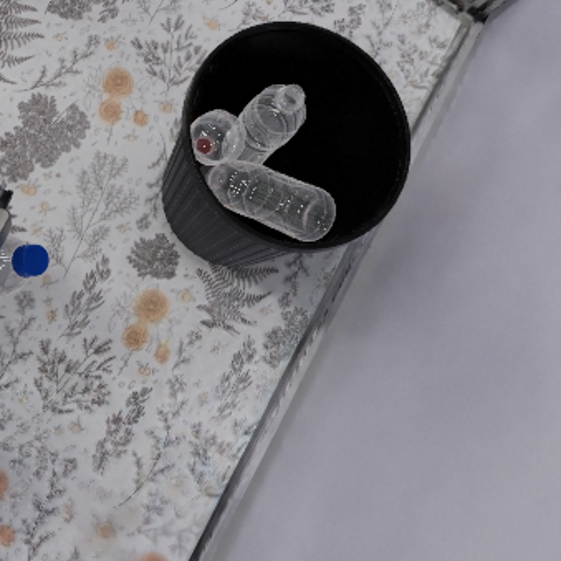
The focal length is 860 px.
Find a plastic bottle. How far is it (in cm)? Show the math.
Position in the image: (290, 194)
Opposite edges: (259, 221), (279, 172)
Size in the image = √((279 - 259)² + (221 - 172)²) = 53 px
True size ≈ 6.2 cm
Depth = focal length · true size / size in the image = 860 · 6.2 / 53 = 100.6 cm
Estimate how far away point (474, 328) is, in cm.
78.1
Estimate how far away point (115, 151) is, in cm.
108.3
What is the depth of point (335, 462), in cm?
89.7
